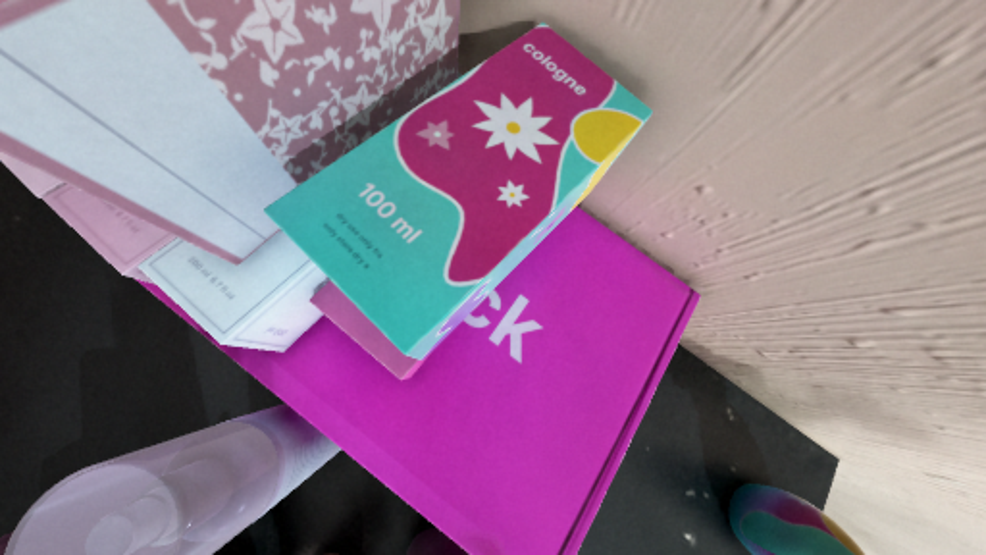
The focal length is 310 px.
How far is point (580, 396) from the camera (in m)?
0.19
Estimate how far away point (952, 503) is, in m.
0.26
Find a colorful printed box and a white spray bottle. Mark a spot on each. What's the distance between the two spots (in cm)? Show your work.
Colorful printed box: pixel (501, 124), depth ≈ 11.6 cm
White spray bottle: pixel (303, 448), depth ≈ 17.6 cm
Difference in the image plane ≈ 19.3 cm
Depth difference = 17.6 - 11.6 = 6.0 cm
Straight-line distance = sqrt(difference in the image plane^2 + depth difference^2) = sqrt(19.3^2 + 6.0^2) = 20.2 cm
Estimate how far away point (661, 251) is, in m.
0.22
